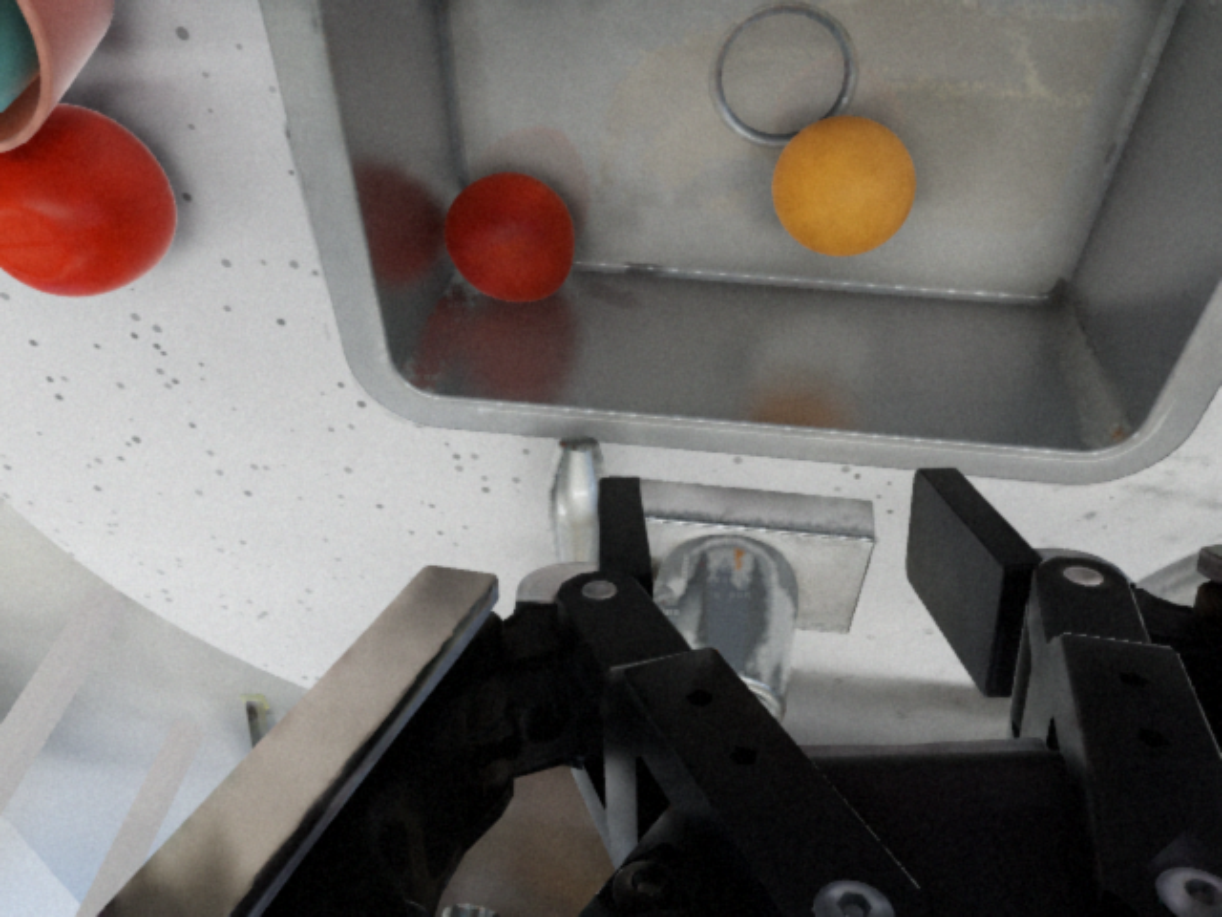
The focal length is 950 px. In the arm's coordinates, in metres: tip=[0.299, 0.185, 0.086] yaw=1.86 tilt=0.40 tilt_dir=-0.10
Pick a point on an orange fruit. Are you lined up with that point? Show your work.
Orange fruit: at (852, 184)
Spot straight below the gripper: (774, 96)
Gap right in the picture ≈ 0.022 m
Gap up in the picture ≈ -0.007 m
Picture right, in the arm's axes = (cos(yaw), sin(yaw)) = (cos(1.86), sin(1.86)) = (-0.285, 0.958)
Picture up, in the arm's axes = (-sin(yaw), cos(yaw)) = (-0.958, -0.285)
Move = gap right · picture right + gap up · picture up = 0.022 · (-0.285, 0.958) + (-0.007) · (-0.958, -0.285) = (0.000, 0.023) m
Goal = tip + move = (0.299, 0.185) + (0.000, 0.023) = (0.299, 0.208) m
Distance to move = √(0.000² + 0.023²) = 0.023 m
Lined up (within 0.02 m)? 0.023 ≥ 0.02, so no
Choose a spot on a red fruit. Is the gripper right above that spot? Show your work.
Red fruit: at (531, 245)
Spot straight below the gripper: (774, 96)
Gap right in the picture ≈ -0.072 m
Gap up in the picture ≈ -0.035 m
Picture right, in the arm's axes = (cos(yaw), sin(yaw)) = (cos(1.86), sin(1.86)) = (-0.285, 0.958)
Picture up, in the arm's axes = (-sin(yaw), cos(yaw)) = (-0.958, -0.285)
Move = gap right · picture right + gap up · picture up = -0.072 · (-0.285, 0.958) + (-0.035) · (-0.958, -0.285) = (0.054, -0.059) m
Goal = tip + move = (0.299, 0.185) + (0.054, -0.059) = (0.353, 0.126) m
Distance to move = √(0.054² + (-0.059)²) = 0.080 m
Lined up (within 0.02 m)? 0.080 ≥ 0.02, so no
